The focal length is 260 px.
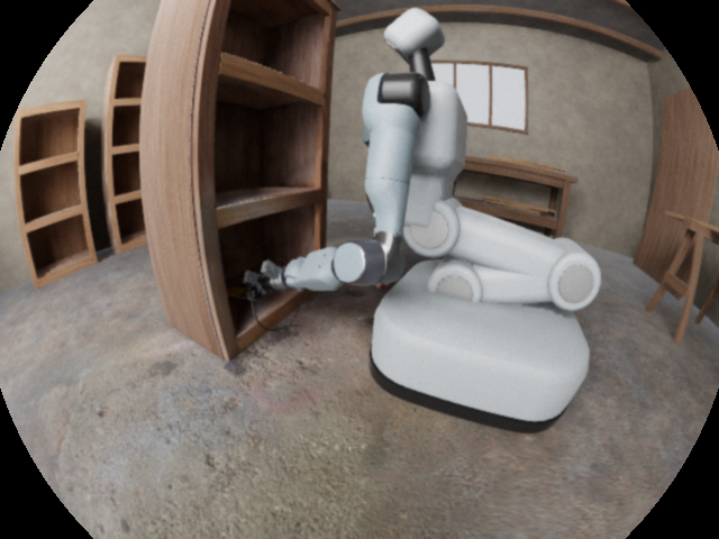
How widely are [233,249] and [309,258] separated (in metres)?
0.656

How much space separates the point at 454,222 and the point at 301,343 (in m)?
0.620

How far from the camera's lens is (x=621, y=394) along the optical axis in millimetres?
507

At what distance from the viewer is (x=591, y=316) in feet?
3.325

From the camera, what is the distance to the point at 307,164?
1.084 meters

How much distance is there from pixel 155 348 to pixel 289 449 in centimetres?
63.4

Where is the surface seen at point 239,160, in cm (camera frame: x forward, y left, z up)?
(105.3, 55.7, 51.0)

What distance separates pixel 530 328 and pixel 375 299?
0.748 m

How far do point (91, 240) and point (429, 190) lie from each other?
244.9 cm

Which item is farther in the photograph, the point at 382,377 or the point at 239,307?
the point at 239,307

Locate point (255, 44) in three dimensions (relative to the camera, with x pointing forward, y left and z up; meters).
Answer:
(0.866, 0.509, 1.103)

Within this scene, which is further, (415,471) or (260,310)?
(260,310)

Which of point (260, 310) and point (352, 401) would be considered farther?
point (260, 310)

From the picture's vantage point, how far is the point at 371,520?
0.329 metres

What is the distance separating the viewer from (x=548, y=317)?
548 mm

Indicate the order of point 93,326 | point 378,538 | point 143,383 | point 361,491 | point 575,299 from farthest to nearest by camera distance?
1. point 93,326
2. point 143,383
3. point 575,299
4. point 361,491
5. point 378,538

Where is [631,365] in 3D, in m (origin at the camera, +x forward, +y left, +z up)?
(0.617, -1.165, -0.411)

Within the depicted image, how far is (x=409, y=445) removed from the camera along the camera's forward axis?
503 millimetres

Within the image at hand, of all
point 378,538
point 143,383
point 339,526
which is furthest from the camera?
point 143,383

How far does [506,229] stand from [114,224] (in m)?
2.647

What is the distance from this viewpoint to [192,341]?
0.785 metres

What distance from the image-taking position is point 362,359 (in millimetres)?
795

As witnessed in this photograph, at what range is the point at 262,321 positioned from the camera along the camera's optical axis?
2.834 feet
